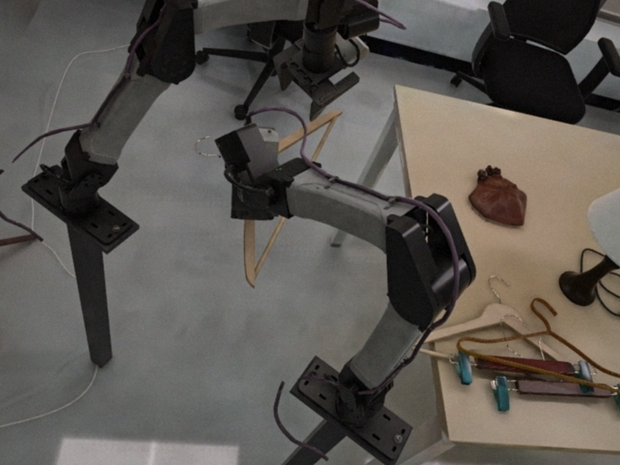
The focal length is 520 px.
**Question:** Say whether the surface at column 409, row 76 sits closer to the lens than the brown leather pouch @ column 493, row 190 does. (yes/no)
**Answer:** no

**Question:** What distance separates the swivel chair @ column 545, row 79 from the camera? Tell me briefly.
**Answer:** Roughly 7.9 feet.

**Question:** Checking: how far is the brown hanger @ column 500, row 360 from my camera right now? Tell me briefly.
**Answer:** Looks like 3.2 feet.

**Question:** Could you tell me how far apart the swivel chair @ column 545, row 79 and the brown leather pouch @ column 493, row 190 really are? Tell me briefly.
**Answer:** Close to 4.6 feet.

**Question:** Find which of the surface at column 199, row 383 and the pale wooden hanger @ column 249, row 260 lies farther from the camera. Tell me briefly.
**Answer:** The surface at column 199, row 383 is farther.

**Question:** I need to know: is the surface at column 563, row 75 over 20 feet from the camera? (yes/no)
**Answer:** no

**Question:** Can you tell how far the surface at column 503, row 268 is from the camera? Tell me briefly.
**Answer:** Estimated at 3.9 feet.

